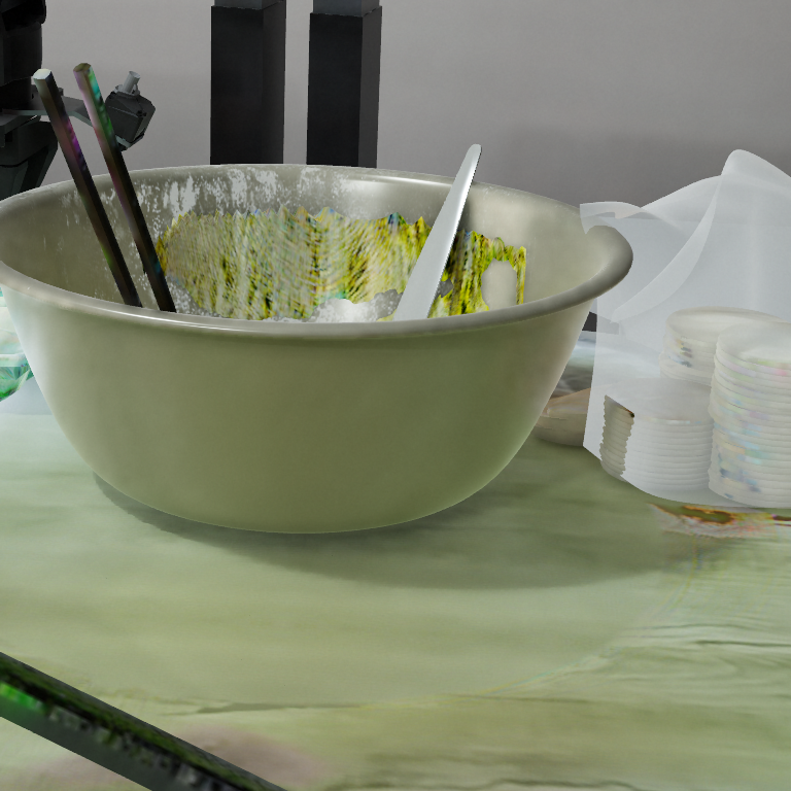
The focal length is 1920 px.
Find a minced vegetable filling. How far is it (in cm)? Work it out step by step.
Pixel: (215, 259)
Edge pixels: (293, 214), (296, 319)
Size in the image = sqrt((296 - 293)^2 + (319 - 214)^2) = 105 px
True size: about 5.8 cm
Depth = focal length * true size / size in the image = 1920 * 5.8 / 105 = 106.1 cm
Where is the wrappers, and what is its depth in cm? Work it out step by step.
Pixel: (618, 434)
Edge pixels: (613, 476), (619, 403)
Size in the image = sqrt((619 - 613)^2 + (476 - 403)^2) = 73 px
True size: about 3.8 cm
Depth = focal length * true size / size in the image = 1920 * 3.8 / 73 = 99.9 cm
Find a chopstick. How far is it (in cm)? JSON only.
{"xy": [95, 97], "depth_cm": 74.5}
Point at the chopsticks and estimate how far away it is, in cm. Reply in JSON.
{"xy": [114, 252], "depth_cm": 78.4}
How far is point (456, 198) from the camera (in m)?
1.04
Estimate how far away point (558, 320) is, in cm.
85.5
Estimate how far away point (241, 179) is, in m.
1.06
